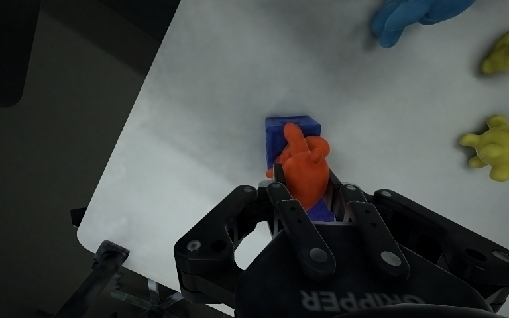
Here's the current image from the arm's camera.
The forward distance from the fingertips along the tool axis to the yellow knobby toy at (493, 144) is 61 mm.
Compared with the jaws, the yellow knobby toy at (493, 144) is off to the right.
